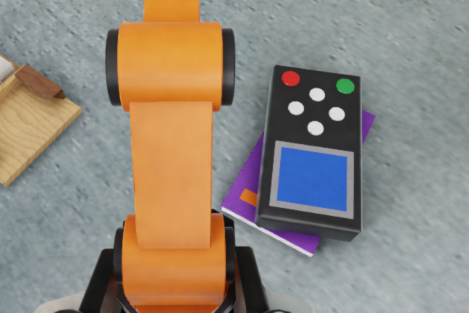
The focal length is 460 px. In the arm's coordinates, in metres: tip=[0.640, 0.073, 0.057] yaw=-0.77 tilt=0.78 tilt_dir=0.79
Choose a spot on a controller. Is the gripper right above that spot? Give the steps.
Controller: pixel (300, 99)
Where the gripper would land: (178, 278)
Offset right in the image: about 0.076 m
Offset up in the image: about 0.133 m
Image right, in the arm's axes = (cos(yaw), sin(yaw)) = (cos(-0.77), sin(-0.77)) = (0.718, -0.696)
Image up, in the arm's axes = (-sin(yaw), cos(yaw)) = (0.696, 0.718)
Move = offset right * image right + offset up * image up = 0.076 * (0.718, -0.696) + 0.133 * (0.696, 0.718) = (0.147, 0.043) m
New position = tip + move = (0.640, 0.073) + (0.147, 0.043) = (0.787, 0.116) m
Distance to move = sqrt(0.147^2 + 0.043^2) = 0.153 m
Lined up (within 0.02 m)? 0.153 >= 0.02, so no
